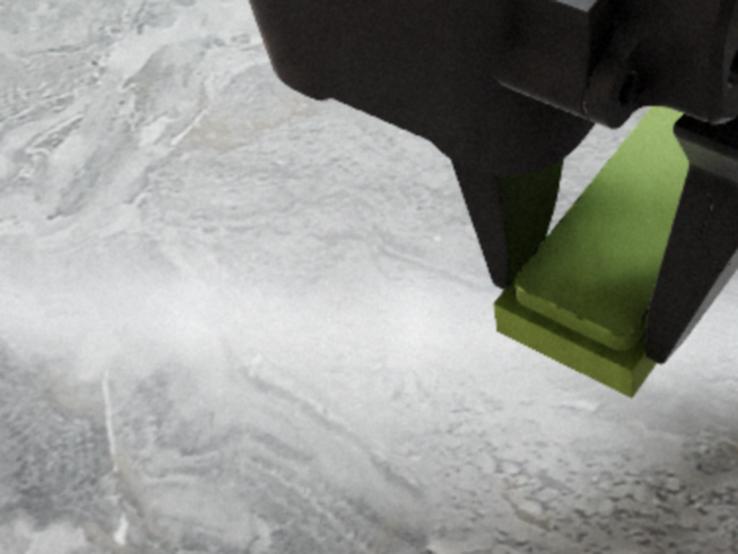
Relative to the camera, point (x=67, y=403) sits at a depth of 14.4 in.
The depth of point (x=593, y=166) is 15.0 in.
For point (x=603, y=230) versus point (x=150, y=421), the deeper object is point (x=150, y=421).
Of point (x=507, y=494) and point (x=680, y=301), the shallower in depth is point (x=680, y=301).
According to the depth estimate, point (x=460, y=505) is 13.1 in from the camera.
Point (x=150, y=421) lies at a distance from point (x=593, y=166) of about 5.2 in.
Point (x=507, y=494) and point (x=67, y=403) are 4.5 in apart.
